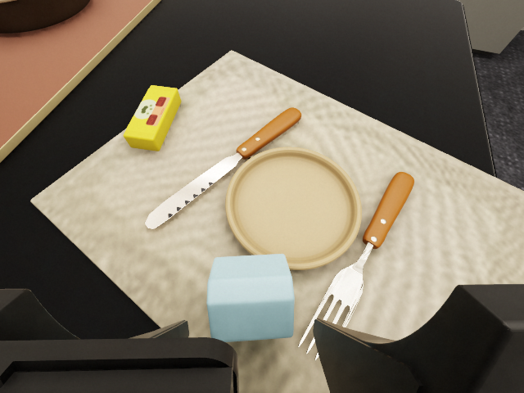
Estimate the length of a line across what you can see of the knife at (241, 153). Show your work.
Real size ≈ 20.3 cm
Edge pixels: (145, 225), (299, 110)
Size in the image = √((299 - 145)² + (225 - 110)²) = 192 px
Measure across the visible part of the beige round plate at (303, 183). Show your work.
Real size ≈ 12.3 cm
Edge pixels: (230, 182), (358, 232)
Size in the image = √((358 - 230)² + (232 - 182)²) = 137 px
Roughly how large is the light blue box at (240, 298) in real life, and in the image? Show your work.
Real size ≈ 4.5 cm
Edge pixels: (207, 300), (293, 295)
Size in the image = √((293 - 207)² + (300 - 295)²) = 86 px
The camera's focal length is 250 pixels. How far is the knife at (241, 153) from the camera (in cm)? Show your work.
Distance from the camera = focal length × real size / size in the image = 250 × 20.3 / 192 = 26.4 cm
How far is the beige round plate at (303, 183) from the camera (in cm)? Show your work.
Distance from the camera = focal length × real size / size in the image = 250 × 12.3 / 137 = 22.4 cm
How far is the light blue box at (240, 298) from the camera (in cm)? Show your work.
Distance from the camera = focal length × real size / size in the image = 250 × 4.5 / 86 = 13.1 cm
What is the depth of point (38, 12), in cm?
33.7
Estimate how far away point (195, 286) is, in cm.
20.2
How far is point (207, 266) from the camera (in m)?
0.210
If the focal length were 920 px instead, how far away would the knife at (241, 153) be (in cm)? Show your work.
Distance from the camera = focal length × real size / size in the image = 920 × 20.3 / 192 = 97.3 cm
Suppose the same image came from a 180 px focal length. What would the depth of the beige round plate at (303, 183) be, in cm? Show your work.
Distance from the camera = focal length × real size / size in the image = 180 × 12.3 / 137 = 16.2 cm
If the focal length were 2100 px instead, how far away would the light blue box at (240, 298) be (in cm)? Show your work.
Distance from the camera = focal length × real size / size in the image = 2100 × 4.5 / 86 = 109.9 cm
